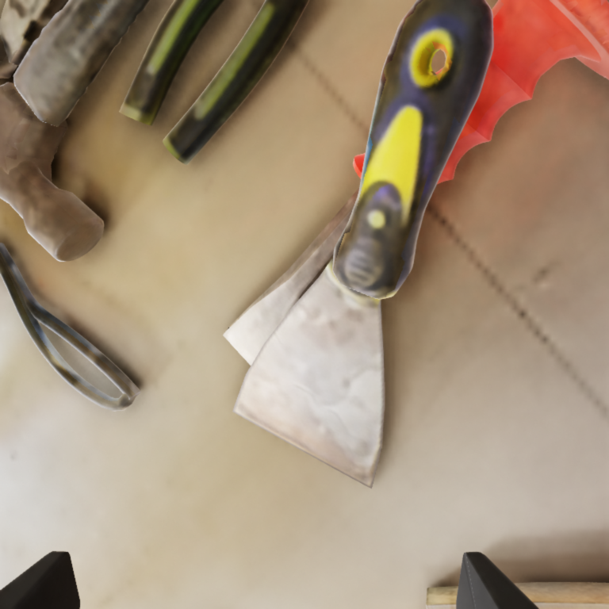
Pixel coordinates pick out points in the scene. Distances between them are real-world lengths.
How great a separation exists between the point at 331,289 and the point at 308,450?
0.090 m

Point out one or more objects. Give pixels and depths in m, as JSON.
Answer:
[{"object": "pliers", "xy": [265, 47], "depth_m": 0.239}, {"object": "putty knife", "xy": [300, 387], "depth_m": 0.258}]

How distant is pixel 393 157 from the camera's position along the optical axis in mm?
187

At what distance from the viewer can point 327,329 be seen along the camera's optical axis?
23.8cm

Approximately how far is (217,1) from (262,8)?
26mm

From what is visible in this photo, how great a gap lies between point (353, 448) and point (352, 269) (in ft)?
0.308

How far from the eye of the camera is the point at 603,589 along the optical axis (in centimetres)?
23.6

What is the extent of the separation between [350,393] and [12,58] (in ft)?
0.775

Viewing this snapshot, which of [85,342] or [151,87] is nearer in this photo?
[151,87]

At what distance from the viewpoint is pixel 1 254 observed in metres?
0.304

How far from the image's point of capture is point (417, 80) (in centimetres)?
17.5

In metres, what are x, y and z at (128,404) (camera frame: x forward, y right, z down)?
(0.291, -0.092, 0.052)

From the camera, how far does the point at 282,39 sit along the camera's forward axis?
9.47 inches

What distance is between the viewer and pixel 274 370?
26.0 cm

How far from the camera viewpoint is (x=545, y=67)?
19.0 cm

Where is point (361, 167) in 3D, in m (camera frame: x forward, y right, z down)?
(0.215, 0.022, -0.053)

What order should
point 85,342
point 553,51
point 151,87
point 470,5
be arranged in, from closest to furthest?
point 470,5, point 553,51, point 151,87, point 85,342

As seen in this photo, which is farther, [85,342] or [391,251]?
[85,342]
